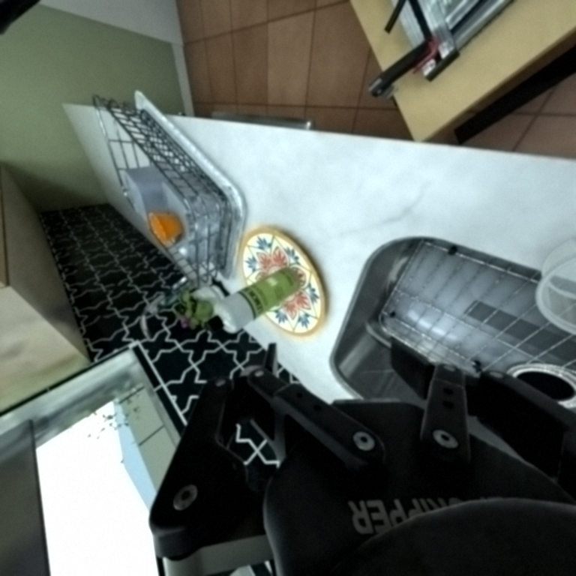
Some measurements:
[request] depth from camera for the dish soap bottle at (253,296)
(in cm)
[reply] 34.9 centimetres
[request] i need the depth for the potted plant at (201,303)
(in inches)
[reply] 25.5 inches
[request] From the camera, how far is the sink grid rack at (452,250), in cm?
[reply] 41.7 centimetres
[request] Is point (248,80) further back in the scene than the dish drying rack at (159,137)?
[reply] yes
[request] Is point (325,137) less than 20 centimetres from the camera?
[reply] no
